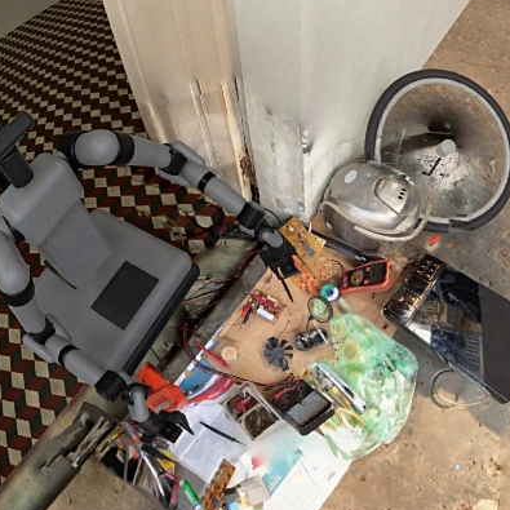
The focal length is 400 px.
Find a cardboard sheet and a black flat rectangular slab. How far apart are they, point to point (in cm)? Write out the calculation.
Cardboard sheet: pixel (248, 349), depth: about 114.9 cm
Black flat rectangular slab: pixel (482, 337), depth: about 105.7 cm
Difference in the image plane: about 71.3 cm
Depth difference = 114.9 - 105.7 = 9.2 cm
Straight-line distance = sqrt(difference in the image plane^2 + depth difference^2) = sqrt(71.3^2 + 9.2^2) = 71.9 cm
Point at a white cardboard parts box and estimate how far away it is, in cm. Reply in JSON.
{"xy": [247, 417], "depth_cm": 94.1}
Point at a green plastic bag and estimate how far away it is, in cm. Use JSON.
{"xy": [369, 353], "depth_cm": 108.9}
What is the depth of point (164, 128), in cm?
146.8
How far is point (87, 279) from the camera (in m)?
1.086
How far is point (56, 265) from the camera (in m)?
0.966
